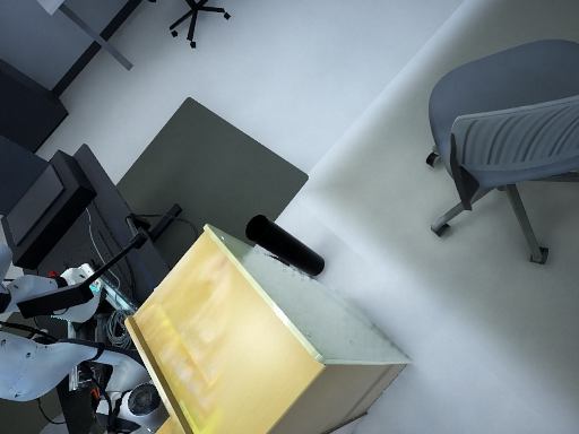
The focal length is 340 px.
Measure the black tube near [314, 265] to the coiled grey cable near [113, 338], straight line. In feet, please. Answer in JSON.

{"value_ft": 2.9}

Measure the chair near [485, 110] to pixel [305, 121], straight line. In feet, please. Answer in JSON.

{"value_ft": 3.8}

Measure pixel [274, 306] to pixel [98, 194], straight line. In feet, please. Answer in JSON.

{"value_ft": 4.2}

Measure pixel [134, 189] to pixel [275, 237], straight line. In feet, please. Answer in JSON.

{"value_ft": 5.4}

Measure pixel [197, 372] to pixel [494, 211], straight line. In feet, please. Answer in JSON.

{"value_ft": 4.4}

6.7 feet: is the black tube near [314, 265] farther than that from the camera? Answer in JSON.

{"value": false}

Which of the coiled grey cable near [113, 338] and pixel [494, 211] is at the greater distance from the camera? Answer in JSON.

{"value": "pixel [494, 211]"}

